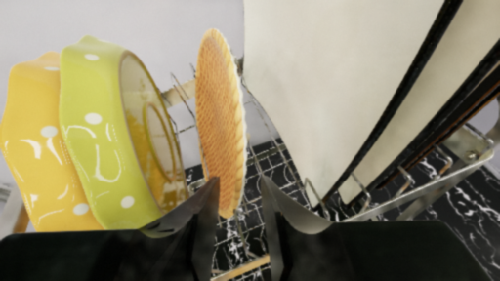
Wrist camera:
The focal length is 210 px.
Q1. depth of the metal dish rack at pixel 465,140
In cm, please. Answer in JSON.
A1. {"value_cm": 17.1}

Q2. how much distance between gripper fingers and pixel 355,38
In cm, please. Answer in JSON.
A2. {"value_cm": 10.7}

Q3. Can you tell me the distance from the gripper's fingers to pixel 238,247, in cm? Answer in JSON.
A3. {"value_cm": 43.7}

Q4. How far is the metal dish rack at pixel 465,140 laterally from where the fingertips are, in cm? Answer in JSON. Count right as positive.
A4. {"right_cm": 18.6}

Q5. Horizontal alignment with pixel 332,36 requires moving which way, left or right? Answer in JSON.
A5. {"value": "right"}

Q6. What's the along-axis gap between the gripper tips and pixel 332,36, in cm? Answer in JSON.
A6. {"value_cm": 5.7}

